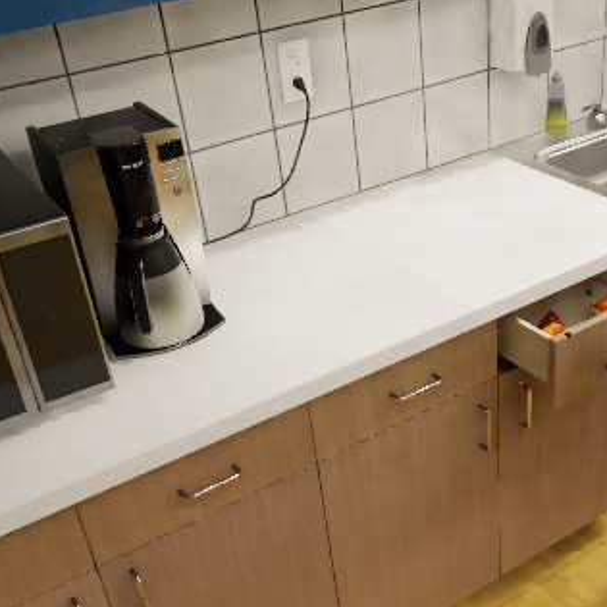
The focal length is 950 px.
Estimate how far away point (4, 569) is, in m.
1.45
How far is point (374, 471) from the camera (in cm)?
185.3
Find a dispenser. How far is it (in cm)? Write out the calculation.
Position in the image: (536, 33)
Edges: (537, 11), (537, 76)
Apparent size = 76 - 11 = 65 px
Actual size: about 14.6 cm
Distance = focal length * actual size / apparent size = 950 * 14.6 / 65 = 213.4 cm
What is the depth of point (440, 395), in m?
1.87
